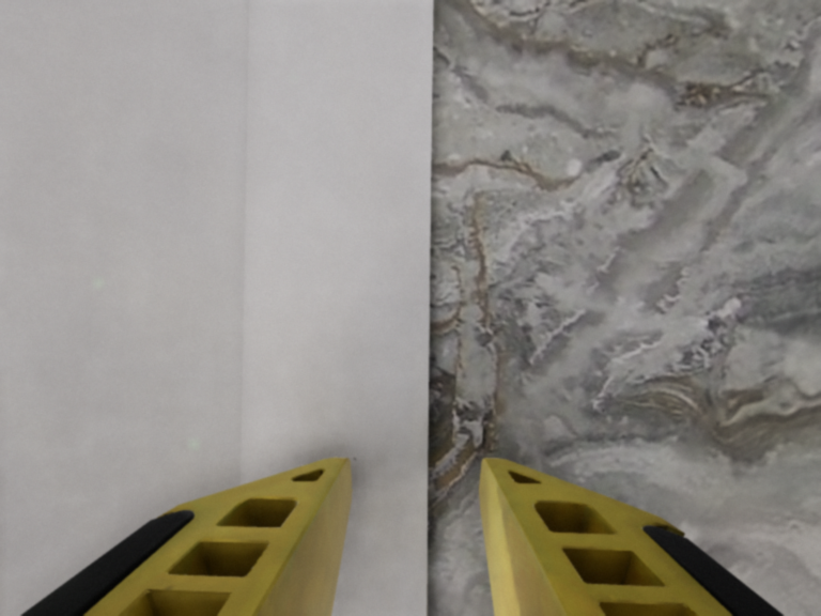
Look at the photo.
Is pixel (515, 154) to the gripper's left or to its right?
Right, no doubt.

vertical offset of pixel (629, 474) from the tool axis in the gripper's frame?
It's 1.6 cm down in the gripper's frame.

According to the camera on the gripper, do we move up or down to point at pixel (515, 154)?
The gripper should go up.

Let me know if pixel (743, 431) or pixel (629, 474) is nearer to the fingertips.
Pixel (629, 474) — that one's closer.

